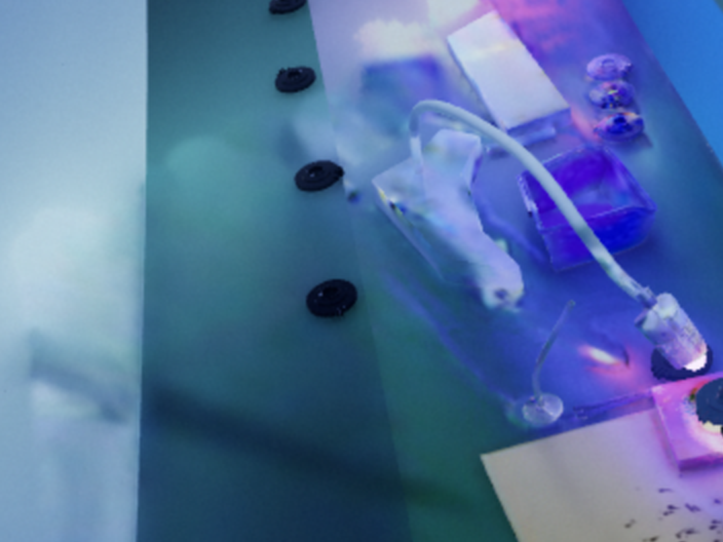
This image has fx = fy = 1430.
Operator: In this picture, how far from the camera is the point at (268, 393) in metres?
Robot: 1.40
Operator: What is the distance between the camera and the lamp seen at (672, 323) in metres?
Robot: 1.16
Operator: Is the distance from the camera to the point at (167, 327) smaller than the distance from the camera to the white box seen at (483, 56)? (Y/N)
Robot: Y
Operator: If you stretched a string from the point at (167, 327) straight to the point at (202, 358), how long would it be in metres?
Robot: 0.07
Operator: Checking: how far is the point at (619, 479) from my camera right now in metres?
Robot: 1.21
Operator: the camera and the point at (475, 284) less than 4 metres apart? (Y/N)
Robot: Y
